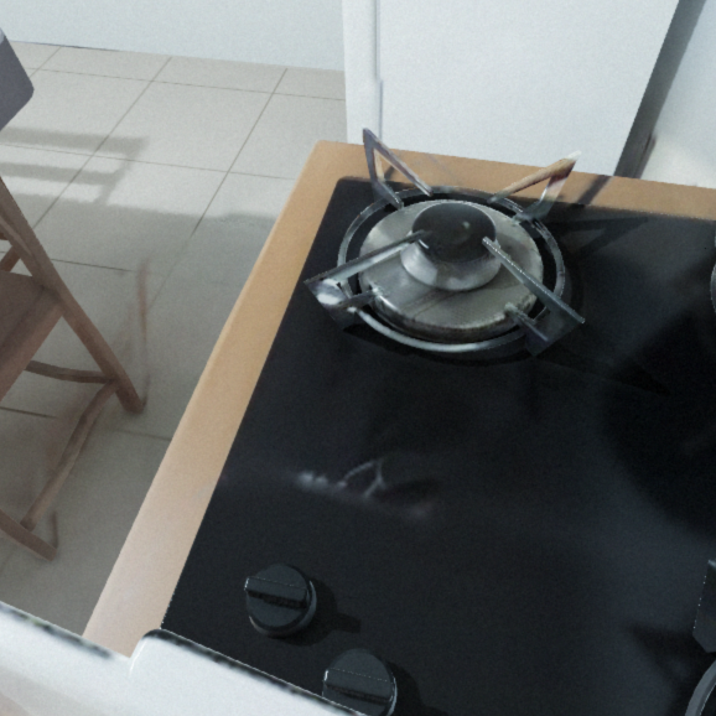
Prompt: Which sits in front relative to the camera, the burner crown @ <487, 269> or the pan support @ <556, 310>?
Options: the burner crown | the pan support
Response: the pan support

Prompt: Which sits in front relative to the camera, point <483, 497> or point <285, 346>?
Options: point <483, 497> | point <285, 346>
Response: point <483, 497>

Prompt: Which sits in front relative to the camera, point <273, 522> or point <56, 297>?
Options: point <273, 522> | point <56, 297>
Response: point <273, 522>

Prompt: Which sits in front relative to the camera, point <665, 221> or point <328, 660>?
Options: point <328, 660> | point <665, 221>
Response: point <328, 660>

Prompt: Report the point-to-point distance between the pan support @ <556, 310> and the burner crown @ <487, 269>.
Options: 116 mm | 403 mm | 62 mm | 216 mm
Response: 62 mm

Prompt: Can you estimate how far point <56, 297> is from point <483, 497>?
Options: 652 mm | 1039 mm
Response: 1039 mm

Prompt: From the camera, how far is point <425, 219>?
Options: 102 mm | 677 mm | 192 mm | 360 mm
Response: 360 mm

